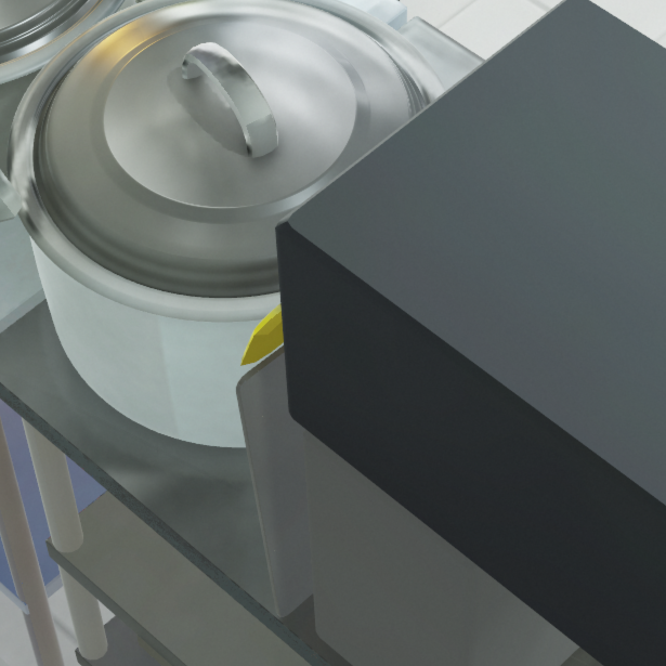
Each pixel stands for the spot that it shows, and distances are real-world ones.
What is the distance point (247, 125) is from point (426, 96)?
0.721 feet

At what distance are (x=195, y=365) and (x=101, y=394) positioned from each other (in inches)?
7.11

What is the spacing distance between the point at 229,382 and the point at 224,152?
0.223 meters

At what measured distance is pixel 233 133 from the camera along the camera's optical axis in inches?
82.09

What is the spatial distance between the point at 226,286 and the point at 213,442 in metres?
0.236

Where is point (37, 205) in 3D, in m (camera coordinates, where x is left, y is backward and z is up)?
(0.285, -2.094, 0.123)

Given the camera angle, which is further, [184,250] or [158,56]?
[158,56]

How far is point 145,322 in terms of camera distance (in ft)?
6.722

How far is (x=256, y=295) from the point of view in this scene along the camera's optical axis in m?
2.023

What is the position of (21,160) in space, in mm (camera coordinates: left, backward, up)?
(306, -2130, 169)

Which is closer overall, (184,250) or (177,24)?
(184,250)

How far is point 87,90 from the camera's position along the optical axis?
214.3 cm

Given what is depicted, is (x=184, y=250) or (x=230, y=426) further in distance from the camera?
(x=230, y=426)

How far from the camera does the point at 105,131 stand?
2.098 meters

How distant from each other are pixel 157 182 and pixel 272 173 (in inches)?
4.29

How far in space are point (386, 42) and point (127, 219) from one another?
1.173 ft

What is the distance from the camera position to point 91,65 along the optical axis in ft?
7.113

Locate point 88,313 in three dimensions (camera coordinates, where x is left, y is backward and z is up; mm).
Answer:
(237, -2099, 19)

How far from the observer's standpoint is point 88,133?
6.907 feet

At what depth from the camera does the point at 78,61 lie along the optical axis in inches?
85.85

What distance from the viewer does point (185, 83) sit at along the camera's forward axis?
2128 mm
